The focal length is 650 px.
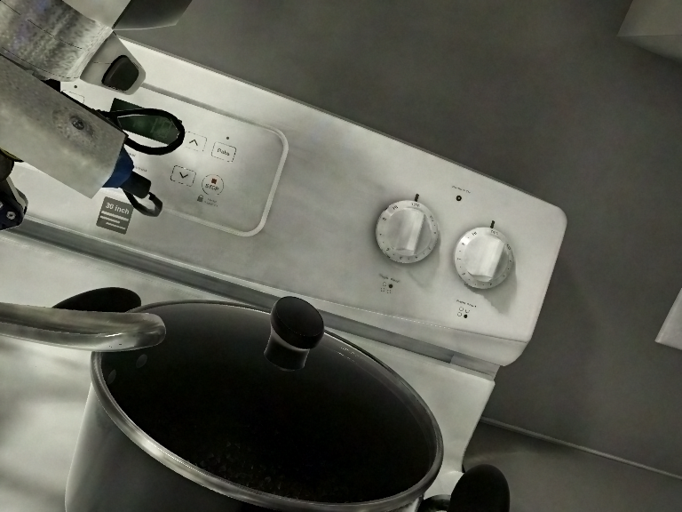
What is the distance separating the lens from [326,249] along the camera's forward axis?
559 millimetres

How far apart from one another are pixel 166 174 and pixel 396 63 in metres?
0.249

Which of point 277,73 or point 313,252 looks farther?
point 277,73

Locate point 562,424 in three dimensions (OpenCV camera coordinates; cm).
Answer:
(26.0, 19.8, 76.5)

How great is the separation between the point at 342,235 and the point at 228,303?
115 mm

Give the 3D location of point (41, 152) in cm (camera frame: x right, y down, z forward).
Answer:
(-14.7, -5.1, 32.0)

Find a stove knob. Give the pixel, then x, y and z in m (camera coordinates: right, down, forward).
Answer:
[482,258], at (0.121, 0.002, 0.559)

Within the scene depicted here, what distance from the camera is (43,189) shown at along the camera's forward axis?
1.725 feet

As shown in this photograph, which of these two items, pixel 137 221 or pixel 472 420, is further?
pixel 472 420

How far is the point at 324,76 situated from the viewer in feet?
2.075

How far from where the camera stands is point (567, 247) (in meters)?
0.699

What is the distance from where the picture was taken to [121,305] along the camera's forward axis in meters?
0.472

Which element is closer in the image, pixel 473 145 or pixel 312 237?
pixel 312 237

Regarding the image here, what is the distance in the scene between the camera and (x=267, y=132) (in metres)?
0.551

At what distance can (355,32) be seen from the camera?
622mm

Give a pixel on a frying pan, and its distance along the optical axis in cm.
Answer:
[100, 336], 25.8 cm

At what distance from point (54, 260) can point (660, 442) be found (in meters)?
0.701

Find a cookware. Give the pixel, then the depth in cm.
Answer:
[306,415], 36.9 cm

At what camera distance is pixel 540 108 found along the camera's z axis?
65.3cm

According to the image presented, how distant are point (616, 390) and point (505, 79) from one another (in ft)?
1.254
